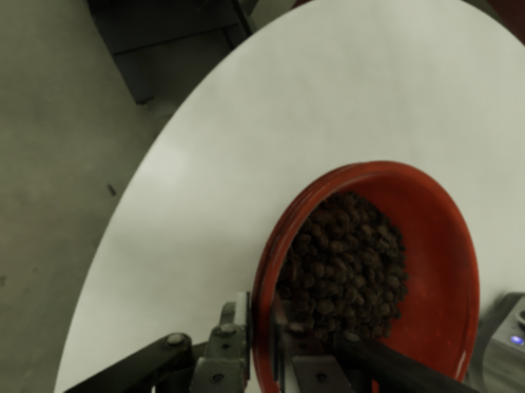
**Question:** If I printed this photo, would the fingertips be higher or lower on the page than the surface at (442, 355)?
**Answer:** Higher

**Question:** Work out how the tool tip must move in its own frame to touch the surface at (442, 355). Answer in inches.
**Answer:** right by 4.9; down by 1.8; forward by 1.4

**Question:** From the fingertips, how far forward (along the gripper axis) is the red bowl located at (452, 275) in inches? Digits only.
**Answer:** 1.6

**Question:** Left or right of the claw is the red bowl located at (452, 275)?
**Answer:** right

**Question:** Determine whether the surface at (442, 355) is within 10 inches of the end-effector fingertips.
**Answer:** Yes

